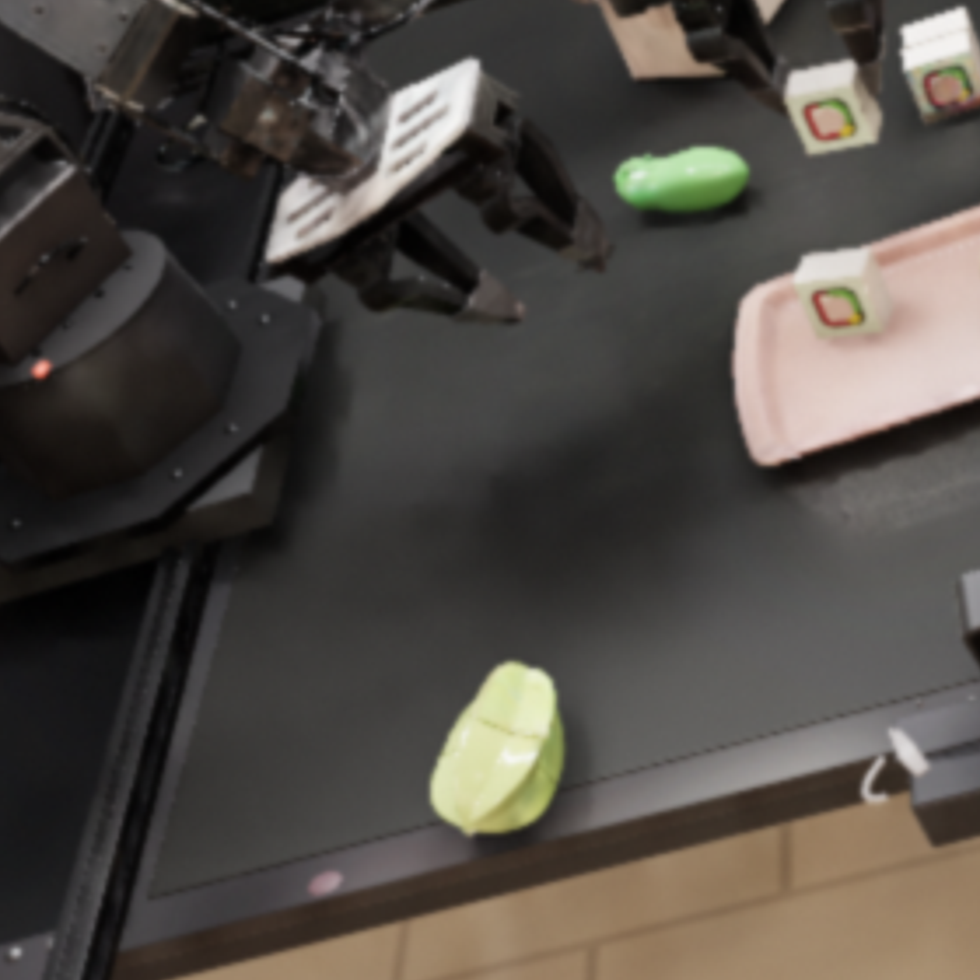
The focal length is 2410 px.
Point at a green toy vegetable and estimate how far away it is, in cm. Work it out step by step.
Pixel: (673, 173)
Edges: (616, 178), (749, 178)
Span in pixels = 749 - 616 = 133 px
True span ~ 7.5 cm
Distance from the camera = focal length * true span / span in pixels = 2410 * 7.5 / 133 = 135.9 cm
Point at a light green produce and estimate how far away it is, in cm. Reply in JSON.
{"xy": [516, 712], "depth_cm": 99.8}
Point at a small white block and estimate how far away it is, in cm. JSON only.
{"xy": [827, 120], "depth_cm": 116.8}
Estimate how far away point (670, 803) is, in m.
0.978
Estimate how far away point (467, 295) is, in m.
1.140
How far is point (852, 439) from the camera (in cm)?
109.0
